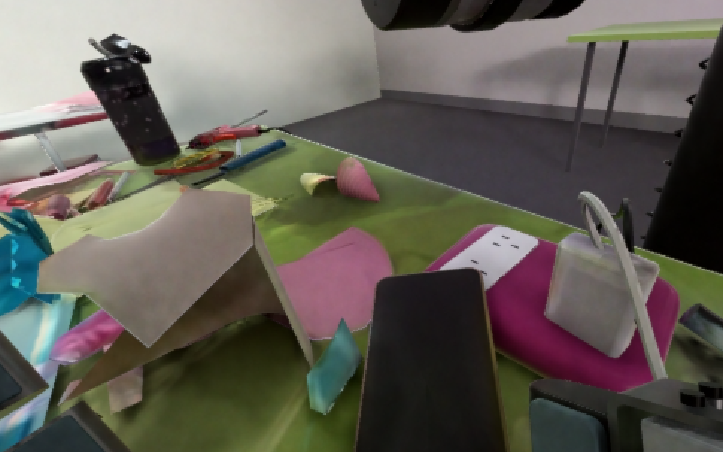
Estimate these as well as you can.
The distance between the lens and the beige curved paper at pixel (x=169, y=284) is 6 inches.
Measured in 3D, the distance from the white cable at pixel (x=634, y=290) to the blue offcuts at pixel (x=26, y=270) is 18 inches.
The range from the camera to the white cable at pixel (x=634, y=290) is 4 inches.
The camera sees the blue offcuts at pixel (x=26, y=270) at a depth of 14 inches.
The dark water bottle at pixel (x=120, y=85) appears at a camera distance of 24 inches.
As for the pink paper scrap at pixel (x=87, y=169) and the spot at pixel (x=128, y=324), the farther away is the pink paper scrap at pixel (x=87, y=169).
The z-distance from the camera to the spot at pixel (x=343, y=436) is 7 inches.
